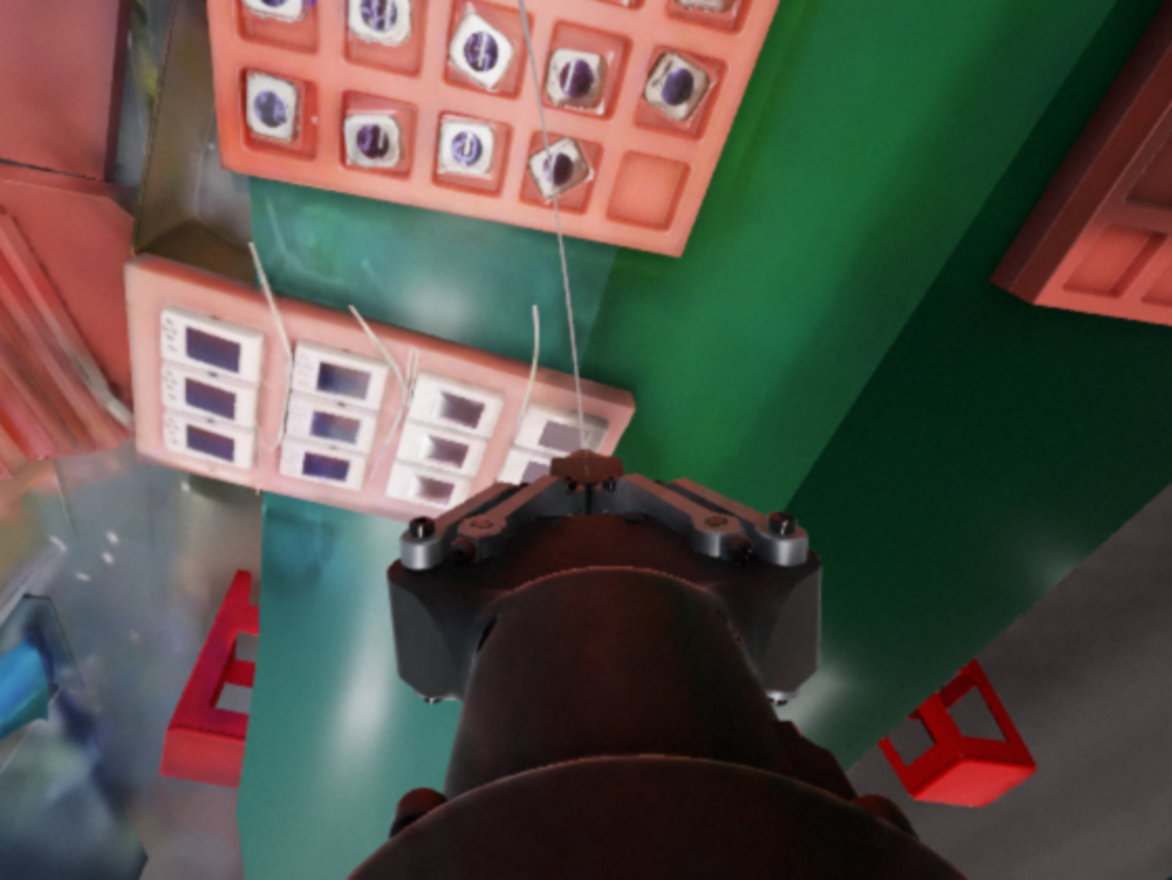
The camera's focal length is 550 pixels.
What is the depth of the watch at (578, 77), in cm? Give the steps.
Actual size ≈ 4.8 cm
Edge pixels: (547, 71), (609, 83)
Size in the image = √((609 - 547)² + (83 - 71)²) = 63 px
Distance = focal length · actual size / size in the image = 550 · 4.8 / 63 = 41.9 cm
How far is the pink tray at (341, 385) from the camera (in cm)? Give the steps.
Actual size ≈ 48.1 cm
Edge pixels: (129, 342), (615, 445)
Size in the image = √((615 - 129)² + (445 - 342)²) = 497 px
Distance = focal length · actual size / size in the image = 550 · 48.1 / 497 = 53.2 cm
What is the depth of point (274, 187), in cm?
47.8
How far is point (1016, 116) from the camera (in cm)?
45.1
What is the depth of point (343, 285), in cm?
52.7
